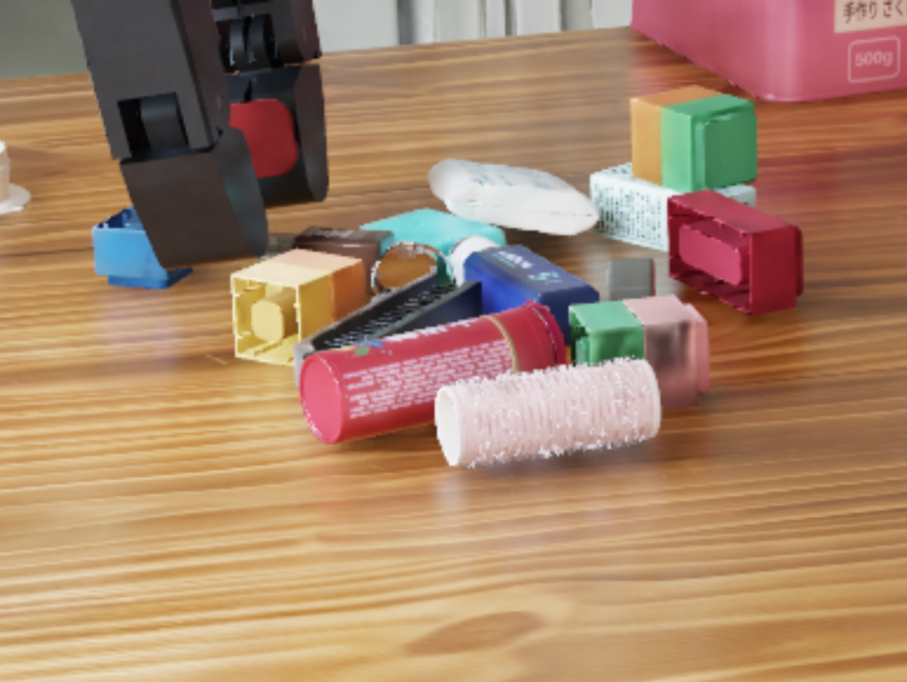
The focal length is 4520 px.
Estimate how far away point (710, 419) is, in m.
1.566
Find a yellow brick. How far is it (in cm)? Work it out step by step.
Location: (290, 299)
Opposite edges: (280, 265), (285, 366)
Apparent span = sqrt((285 - 280)^2 + (366 - 265)^2) = 101 px
Actual span ≈ 3.7 cm
Depth = focal length * actual span / apparent span = 4520 * 3.7 / 101 = 165.6 cm
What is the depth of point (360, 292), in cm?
166.2
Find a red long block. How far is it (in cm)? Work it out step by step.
Location: (708, 231)
Opposite edges: (713, 295), (751, 207)
Apparent span = sqrt((751 - 713)^2 + (295 - 207)^2) = 96 px
Actual span ≈ 3.7 cm
Depth = focal length * actual span / apparent span = 4520 * 3.7 / 96 = 174.2 cm
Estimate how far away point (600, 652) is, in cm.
136.3
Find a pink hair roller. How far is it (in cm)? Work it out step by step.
Location: (482, 424)
Opposite edges: (437, 427), (660, 396)
Apparent span = sqrt((660 - 437)^2 + (427 - 396)^2) = 225 px
Actual span ≈ 7.6 cm
Depth = focal length * actual span / apparent span = 4520 * 7.6 / 225 = 152.7 cm
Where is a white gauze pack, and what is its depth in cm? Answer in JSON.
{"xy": [551, 212], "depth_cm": 175.3}
